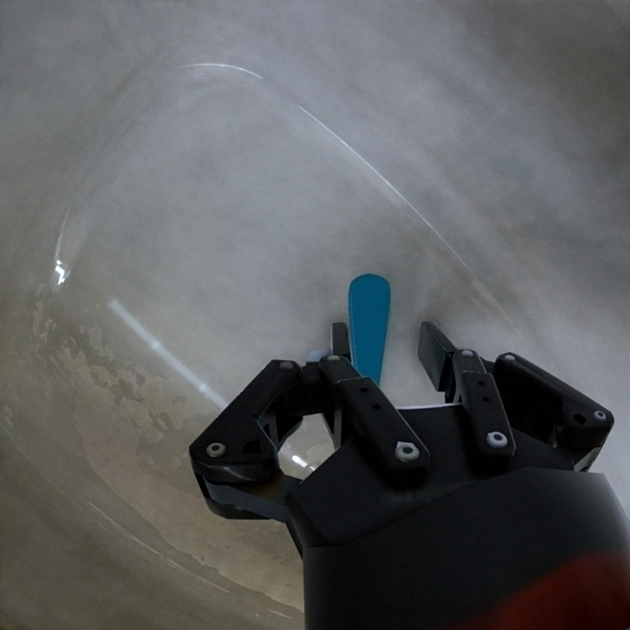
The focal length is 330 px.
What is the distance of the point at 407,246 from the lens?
0.176 m

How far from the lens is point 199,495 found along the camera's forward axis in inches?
8.28

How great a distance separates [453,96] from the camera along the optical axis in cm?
9.3

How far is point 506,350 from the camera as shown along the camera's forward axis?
18.9 cm

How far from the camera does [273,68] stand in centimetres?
14.4

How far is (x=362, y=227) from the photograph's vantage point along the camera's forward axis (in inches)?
6.84

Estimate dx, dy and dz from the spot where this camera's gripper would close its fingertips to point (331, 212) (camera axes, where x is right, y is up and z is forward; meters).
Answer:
(-0.027, 0.069, 0.000)

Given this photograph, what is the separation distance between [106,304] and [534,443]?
0.231 m

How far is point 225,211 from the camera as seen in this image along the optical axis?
171 mm

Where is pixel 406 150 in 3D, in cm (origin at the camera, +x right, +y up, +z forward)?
(4.6, 8.3, 14.5)

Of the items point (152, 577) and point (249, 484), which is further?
point (152, 577)

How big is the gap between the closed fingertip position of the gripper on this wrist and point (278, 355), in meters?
0.061

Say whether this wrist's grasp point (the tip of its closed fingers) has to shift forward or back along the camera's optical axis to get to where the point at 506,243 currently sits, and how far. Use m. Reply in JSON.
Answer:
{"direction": "back", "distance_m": 0.027}

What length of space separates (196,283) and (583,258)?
19.8 cm

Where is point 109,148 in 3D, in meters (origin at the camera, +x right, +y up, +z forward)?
(-0.124, 0.101, 0.151)

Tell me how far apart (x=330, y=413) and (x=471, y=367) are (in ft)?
0.191

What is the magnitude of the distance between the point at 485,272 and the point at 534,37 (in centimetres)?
13.7

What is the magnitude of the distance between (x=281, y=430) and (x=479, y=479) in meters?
0.074

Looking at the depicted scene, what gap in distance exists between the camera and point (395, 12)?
0.074m

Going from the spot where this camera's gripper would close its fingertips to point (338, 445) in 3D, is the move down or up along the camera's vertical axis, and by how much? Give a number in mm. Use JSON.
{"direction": "down", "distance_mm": 34}

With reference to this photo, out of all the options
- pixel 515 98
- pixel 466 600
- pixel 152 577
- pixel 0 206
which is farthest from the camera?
pixel 152 577

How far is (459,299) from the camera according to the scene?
182 millimetres

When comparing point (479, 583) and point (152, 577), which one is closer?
point (479, 583)

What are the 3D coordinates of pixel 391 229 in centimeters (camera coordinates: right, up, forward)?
(4.3, 4.8, 17.4)

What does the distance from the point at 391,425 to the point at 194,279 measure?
142 mm

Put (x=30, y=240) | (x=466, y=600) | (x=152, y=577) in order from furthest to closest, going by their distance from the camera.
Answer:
(x=152, y=577)
(x=30, y=240)
(x=466, y=600)

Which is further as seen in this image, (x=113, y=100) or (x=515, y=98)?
(x=113, y=100)
